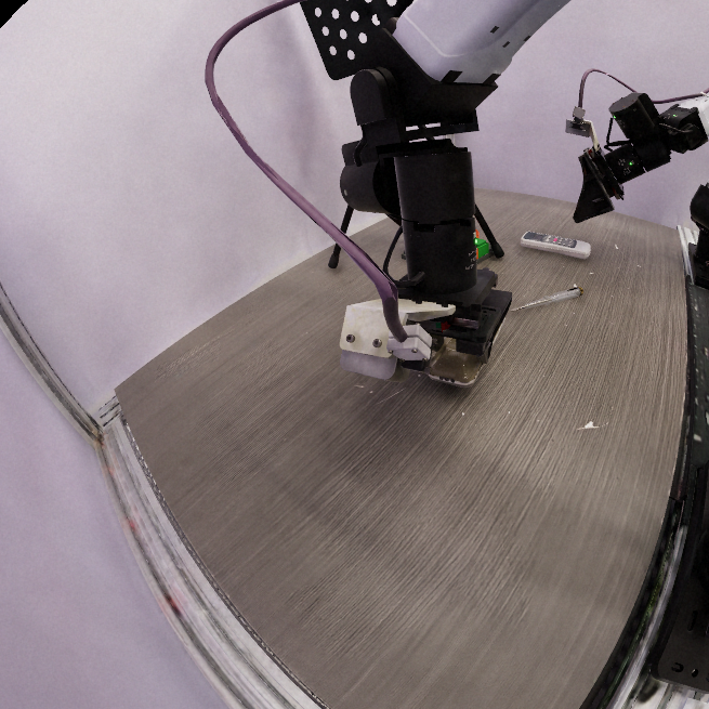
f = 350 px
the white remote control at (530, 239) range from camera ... 57.0 cm
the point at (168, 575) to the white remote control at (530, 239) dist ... 75.1 cm
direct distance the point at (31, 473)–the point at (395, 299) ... 36.8 cm
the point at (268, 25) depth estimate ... 46.7 cm
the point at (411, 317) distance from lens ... 21.9 cm
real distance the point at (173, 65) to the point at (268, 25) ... 22.3 cm
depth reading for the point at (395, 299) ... 14.0 cm
